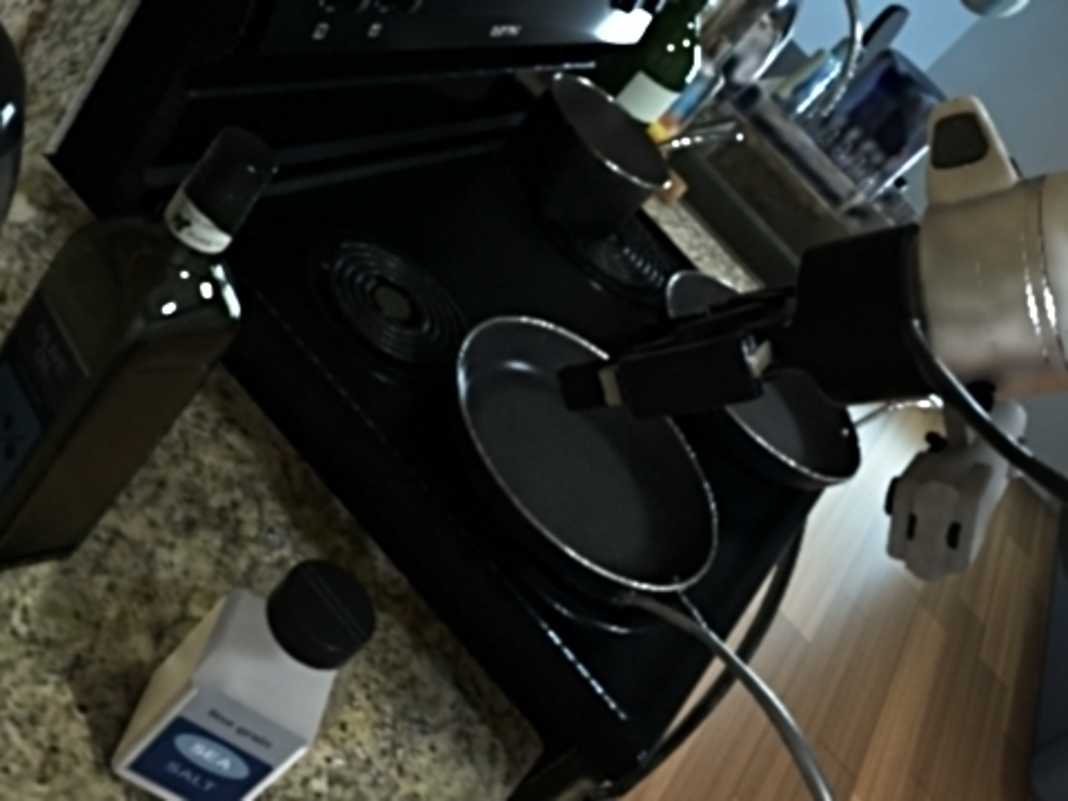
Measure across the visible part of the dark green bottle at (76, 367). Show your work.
Real size ≈ 9.6 cm
Opposite edges: (13, 322), (167, 431)
Size in the image = √((167 − 13)² + (431 − 322)²) = 189 px
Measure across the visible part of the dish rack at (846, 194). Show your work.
Real size ≈ 11.2 cm
Opposite edges: (805, 182), (847, 142)
Size in the image = √((847 − 805)² + (182 − 142)²) = 58 px
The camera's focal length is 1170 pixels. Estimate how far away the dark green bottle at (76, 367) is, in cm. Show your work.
Depth = focal length × real size ÷ size in the image = 1170 × 9.6 ÷ 189 = 59.4 cm
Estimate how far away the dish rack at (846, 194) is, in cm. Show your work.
Depth = focal length × real size ÷ size in the image = 1170 × 11.2 ÷ 58 = 225.9 cm
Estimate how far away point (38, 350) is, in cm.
59.0
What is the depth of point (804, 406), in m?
1.397
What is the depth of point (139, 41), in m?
0.859
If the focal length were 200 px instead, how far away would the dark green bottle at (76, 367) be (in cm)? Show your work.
Depth = focal length × real size ÷ size in the image = 200 × 9.6 ÷ 189 = 10.2 cm
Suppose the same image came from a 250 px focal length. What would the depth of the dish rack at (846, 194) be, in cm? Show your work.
Depth = focal length × real size ÷ size in the image = 250 × 11.2 ÷ 58 = 48.3 cm
